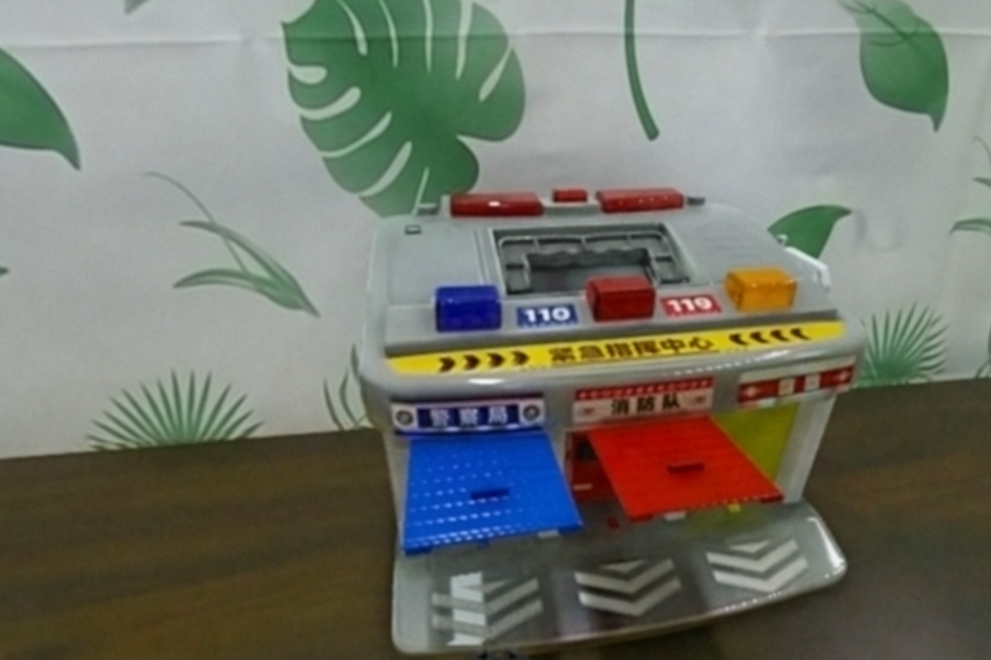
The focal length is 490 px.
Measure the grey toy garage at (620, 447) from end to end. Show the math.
True size ≈ 24.4 cm
Edge pixels: (600, 190), (635, 638)
Size in pixels = √((635 − 600)² + (638 − 190)²) = 449 px
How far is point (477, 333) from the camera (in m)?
0.214
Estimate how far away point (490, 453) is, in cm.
18.8
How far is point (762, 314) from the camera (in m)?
0.234
